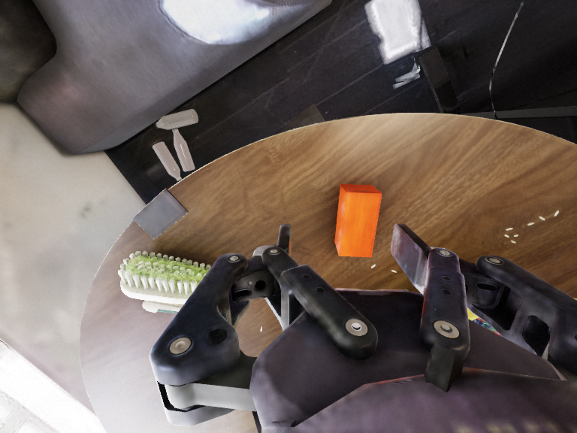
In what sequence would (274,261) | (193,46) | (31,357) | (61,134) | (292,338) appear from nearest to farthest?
1. (292,338)
2. (274,261)
3. (31,357)
4. (193,46)
5. (61,134)

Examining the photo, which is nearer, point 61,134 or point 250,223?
point 250,223

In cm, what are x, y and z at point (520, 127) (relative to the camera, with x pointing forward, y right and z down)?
(20.4, 19.0, -7.3)

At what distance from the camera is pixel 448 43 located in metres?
1.079

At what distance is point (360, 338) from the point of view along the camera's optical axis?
0.067 m

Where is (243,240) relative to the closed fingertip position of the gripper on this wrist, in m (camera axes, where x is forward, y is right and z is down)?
(0.080, -0.080, 0.013)

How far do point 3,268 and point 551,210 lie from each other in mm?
1079

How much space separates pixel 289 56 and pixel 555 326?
1.285 meters

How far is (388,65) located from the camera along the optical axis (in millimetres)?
1115

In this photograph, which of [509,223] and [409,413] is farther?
[509,223]

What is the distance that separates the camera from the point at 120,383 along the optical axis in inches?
13.16

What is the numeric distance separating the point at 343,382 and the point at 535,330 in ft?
0.286

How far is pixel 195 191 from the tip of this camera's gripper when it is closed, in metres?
0.143

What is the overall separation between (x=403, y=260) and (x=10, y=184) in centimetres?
109.4

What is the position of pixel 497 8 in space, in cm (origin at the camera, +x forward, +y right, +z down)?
(103.0, 86.9, -86.2)

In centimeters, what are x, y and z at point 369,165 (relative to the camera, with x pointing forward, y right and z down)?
(21.9, 7.1, -4.5)

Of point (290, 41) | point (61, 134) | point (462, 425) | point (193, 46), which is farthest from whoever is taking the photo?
point (290, 41)

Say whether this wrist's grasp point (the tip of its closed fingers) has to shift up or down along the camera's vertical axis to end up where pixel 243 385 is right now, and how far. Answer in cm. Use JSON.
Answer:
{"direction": "down", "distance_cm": 3.5}

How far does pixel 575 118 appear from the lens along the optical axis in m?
0.603

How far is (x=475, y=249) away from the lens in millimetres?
244

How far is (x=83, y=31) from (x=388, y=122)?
1029 mm

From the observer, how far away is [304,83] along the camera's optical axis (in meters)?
1.153

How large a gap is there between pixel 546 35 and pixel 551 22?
4.5cm

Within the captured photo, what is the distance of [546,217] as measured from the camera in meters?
0.230

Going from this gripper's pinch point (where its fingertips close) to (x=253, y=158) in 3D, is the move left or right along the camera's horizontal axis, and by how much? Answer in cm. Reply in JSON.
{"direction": "left", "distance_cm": 6.6}

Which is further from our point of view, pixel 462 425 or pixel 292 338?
pixel 292 338

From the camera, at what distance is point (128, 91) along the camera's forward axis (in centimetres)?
85.9
